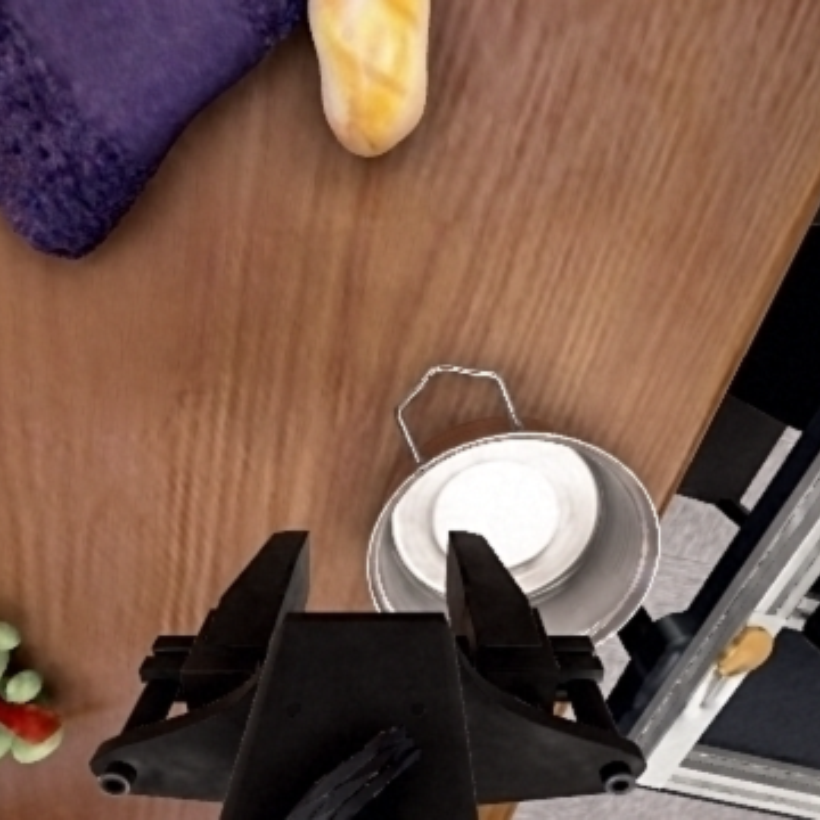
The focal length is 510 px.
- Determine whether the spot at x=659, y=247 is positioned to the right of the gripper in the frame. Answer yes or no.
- Yes.
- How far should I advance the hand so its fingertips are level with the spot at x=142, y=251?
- Roughly 0.041 meters ahead of the tips.
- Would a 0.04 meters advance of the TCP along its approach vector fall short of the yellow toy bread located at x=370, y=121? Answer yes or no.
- No.
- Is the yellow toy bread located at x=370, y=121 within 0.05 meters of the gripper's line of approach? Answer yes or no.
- No.
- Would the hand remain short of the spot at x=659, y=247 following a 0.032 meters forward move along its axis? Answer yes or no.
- Yes.
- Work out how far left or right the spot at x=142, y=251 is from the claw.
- 0.077 meters left to line up with the spot at x=142, y=251.
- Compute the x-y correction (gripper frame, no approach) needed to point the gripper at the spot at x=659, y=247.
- Aligning the claw with the spot at x=659, y=247 in gripper coordinates takes 0.092 meters right and 0.086 meters up.
